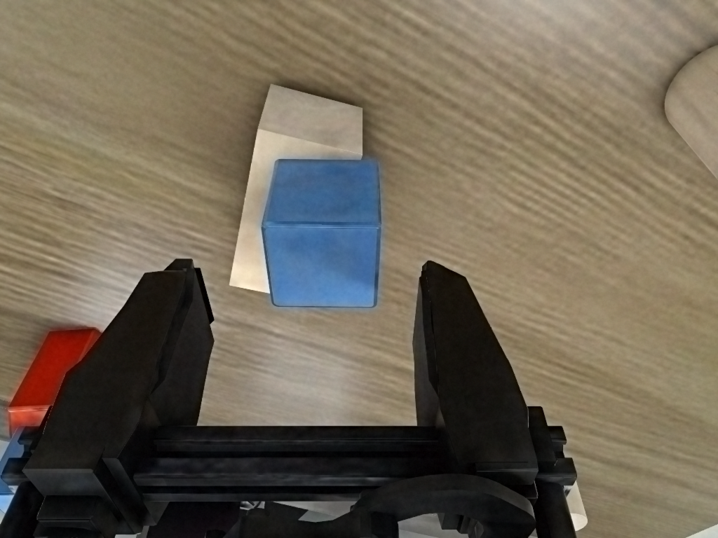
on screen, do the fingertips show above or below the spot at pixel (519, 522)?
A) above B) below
A)
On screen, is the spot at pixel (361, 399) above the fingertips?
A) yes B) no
B)
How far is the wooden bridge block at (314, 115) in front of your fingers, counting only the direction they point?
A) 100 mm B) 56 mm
B)
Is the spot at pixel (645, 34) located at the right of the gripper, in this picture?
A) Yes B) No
A)
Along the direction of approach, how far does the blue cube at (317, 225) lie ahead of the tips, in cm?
1.1 cm
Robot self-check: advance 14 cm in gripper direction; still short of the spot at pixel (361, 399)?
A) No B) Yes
A)
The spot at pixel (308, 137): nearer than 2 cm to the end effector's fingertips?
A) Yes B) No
B)
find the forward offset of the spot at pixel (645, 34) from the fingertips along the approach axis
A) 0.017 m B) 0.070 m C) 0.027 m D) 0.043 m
B)
